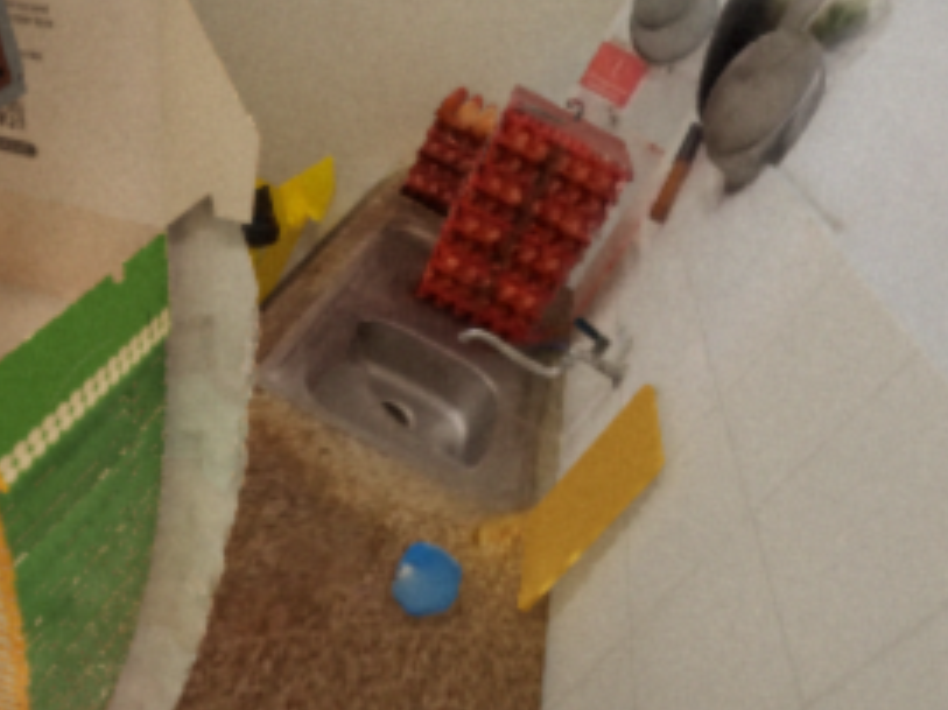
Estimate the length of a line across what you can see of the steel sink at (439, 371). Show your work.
True span ≈ 47.0 cm
Endpoints: (311, 306), (527, 417)
Span in the image = sqrt((527 - 311)^2 + (417 - 306)^2) = 243 px
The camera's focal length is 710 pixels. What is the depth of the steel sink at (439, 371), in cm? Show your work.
Depth = focal length * true span / span in the image = 710 * 47.0 / 243 = 137.3 cm
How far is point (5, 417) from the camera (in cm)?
24.8
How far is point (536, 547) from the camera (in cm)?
104.3
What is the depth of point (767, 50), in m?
1.116
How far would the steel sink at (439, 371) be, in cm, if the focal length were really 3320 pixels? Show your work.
Depth = focal length * true span / span in the image = 3320 * 47.0 / 243 = 642.1 cm
